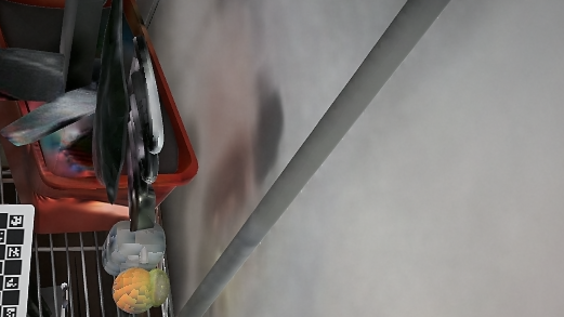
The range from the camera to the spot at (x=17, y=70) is 1183 millimeters.
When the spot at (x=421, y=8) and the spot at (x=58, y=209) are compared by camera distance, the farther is the spot at (x=58, y=209).
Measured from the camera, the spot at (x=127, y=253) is 1288 millimeters away.
